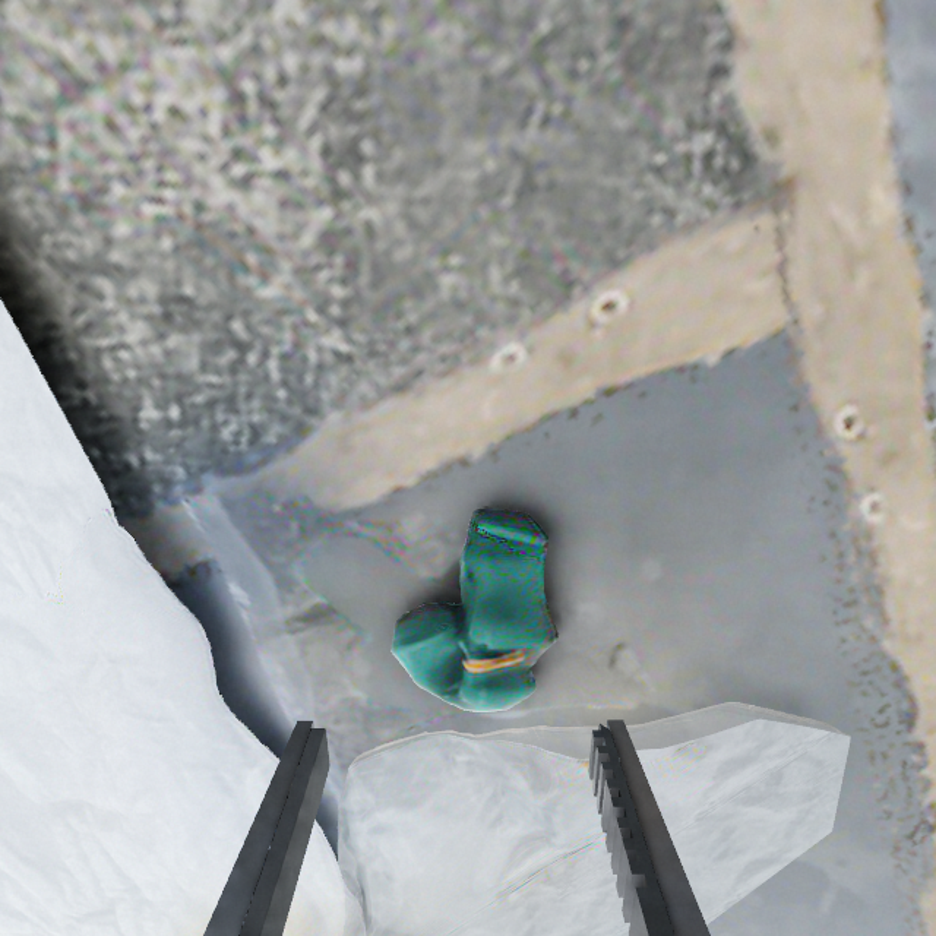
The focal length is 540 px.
[request] By how much should the gripper move forward to bring its tips level with point 930,366 in cm?
[reply] 4.1
[request] Align with point 913,101: left or right?
[reply] right
[request] Work out how far the gripper fingertips are from point 250,815. Give it in cm.
[reply] 9.4
[request] Tell me the horizontal and vertical moves to align the end effector with point 930,366. Give it in cm. Positive means left and up.
[reply] -11.5, 7.8
